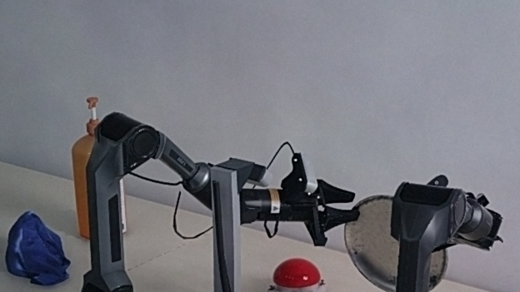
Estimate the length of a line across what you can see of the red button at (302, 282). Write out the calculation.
True size ≈ 10.6 cm
Edge pixels: (272, 276), (325, 288)
Size in the image = √((325 − 272)² + (288 − 276)²) = 54 px
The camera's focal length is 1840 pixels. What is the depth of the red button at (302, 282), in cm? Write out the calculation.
Depth = focal length × true size ÷ size in the image = 1840 × 10.6 ÷ 54 = 361.2 cm
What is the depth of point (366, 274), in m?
3.280
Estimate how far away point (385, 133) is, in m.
3.529
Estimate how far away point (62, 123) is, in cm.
410.0
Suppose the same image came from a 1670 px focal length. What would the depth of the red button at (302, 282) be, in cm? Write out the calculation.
Depth = focal length × true size ÷ size in the image = 1670 × 10.6 ÷ 54 = 327.8 cm
